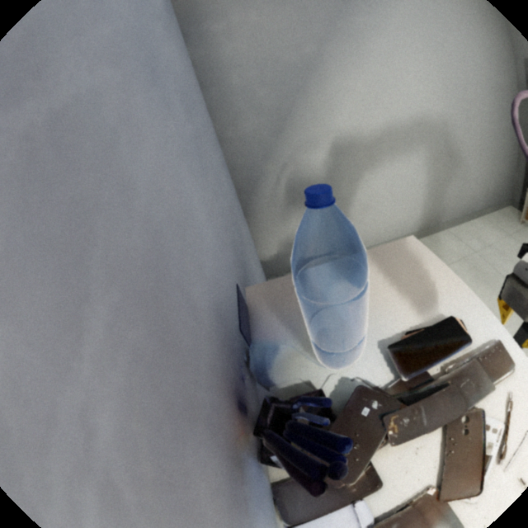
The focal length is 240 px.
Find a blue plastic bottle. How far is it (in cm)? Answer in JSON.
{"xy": [329, 268], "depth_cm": 24.7}
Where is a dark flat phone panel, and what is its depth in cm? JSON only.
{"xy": [451, 406], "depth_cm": 24.0}
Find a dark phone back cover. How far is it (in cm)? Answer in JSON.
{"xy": [457, 451], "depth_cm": 18.9}
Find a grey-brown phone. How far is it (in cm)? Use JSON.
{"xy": [488, 358], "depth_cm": 27.1}
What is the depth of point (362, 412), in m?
0.283
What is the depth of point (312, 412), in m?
0.340
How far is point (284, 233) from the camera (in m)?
1.539
